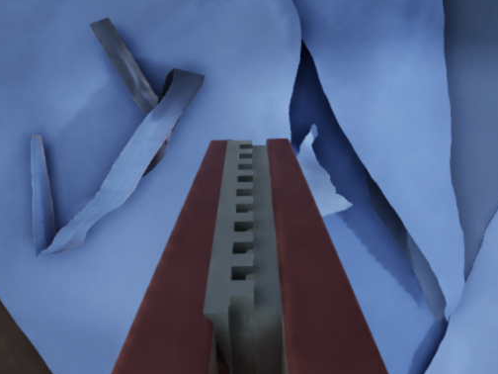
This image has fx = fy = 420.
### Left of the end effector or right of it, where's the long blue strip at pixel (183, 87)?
left

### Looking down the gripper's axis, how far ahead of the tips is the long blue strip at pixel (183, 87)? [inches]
5.5 inches

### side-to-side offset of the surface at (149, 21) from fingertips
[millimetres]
left by 49 millimetres

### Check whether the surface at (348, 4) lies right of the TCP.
yep

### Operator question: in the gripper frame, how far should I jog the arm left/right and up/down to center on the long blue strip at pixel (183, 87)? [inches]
left by 1.3 inches; down by 0.5 inches

